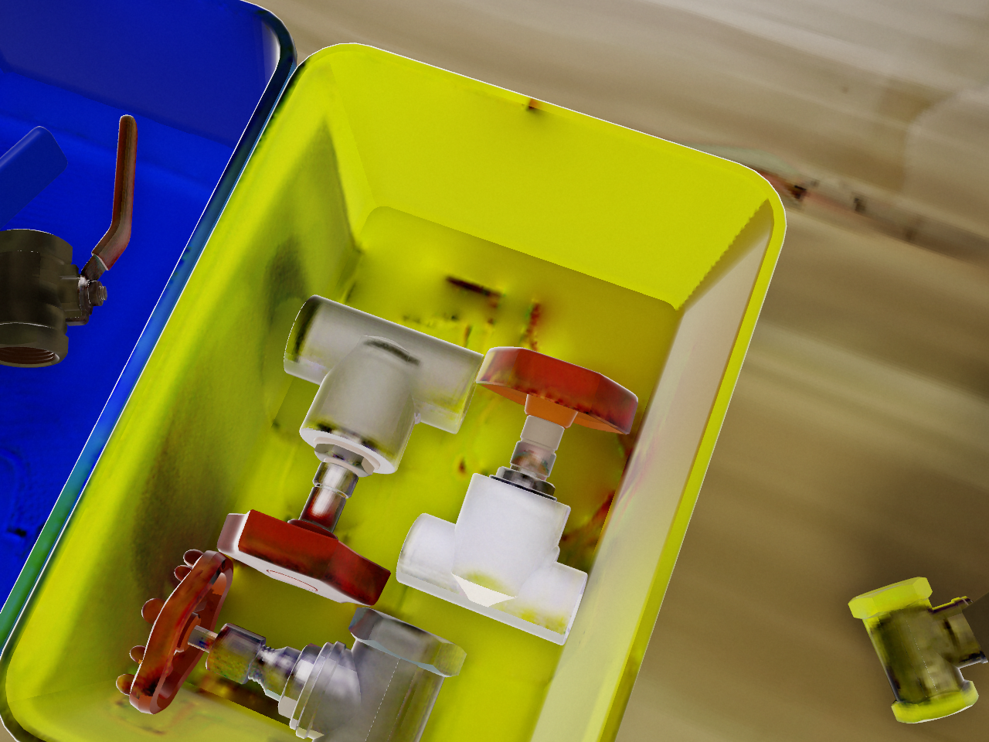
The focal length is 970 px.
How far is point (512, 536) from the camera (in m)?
0.335
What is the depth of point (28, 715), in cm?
29.3
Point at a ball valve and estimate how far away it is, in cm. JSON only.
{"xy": [62, 293], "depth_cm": 38.7}
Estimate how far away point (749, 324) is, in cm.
31.2
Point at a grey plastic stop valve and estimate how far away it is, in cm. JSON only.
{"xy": [337, 344], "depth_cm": 35.9}
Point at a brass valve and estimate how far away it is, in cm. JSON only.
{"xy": [900, 617], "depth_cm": 33.7}
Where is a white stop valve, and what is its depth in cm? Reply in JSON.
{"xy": [471, 570], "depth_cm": 33.6}
